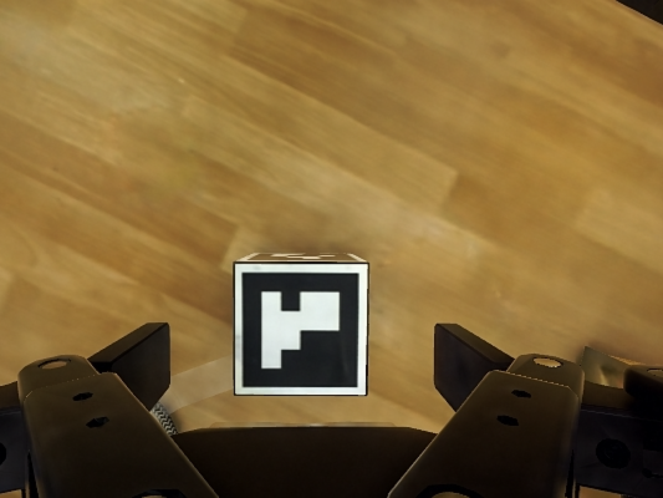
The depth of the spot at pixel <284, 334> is 15 cm.
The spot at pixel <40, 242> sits 19 cm from the camera.
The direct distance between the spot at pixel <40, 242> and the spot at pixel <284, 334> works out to 16 cm.
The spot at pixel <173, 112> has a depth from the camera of 19 cm.
